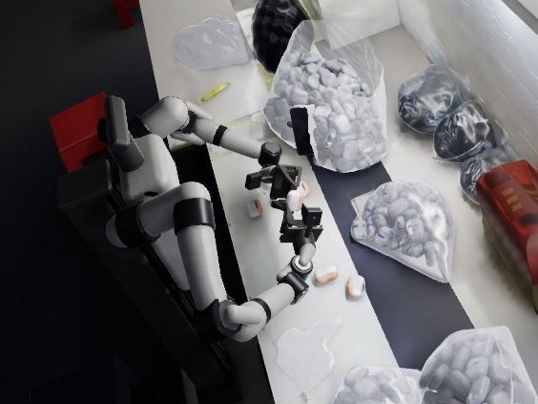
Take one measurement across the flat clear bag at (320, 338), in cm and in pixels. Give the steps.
Real size ≈ 18.9 cm
Endpoints: (286, 373), (340, 319)
Apparent size = sqrt((340 - 286)^2 + (373 - 319)^2) = 76 px
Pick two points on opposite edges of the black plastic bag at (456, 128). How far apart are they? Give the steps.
Real size ≈ 18.4 cm
Endpoints: (434, 149), (481, 106)
Apparent size = sqrt((481 - 434)^2 + (149 - 106)^2) = 64 px
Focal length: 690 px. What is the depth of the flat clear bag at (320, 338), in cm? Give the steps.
Depth = focal length * real size / apparent size = 690 * 18.9 / 76 = 171.6 cm
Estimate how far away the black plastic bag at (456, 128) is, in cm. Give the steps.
Depth = focal length * real size / apparent size = 690 * 18.4 / 64 = 198.4 cm
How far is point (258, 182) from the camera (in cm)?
188.6
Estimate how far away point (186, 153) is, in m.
3.507
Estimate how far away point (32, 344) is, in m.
2.875
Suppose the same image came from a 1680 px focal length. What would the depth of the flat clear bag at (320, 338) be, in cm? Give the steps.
Depth = focal length * real size / apparent size = 1680 * 18.9 / 76 = 417.8 cm
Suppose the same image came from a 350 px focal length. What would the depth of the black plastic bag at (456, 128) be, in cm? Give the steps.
Depth = focal length * real size / apparent size = 350 * 18.4 / 64 = 100.6 cm
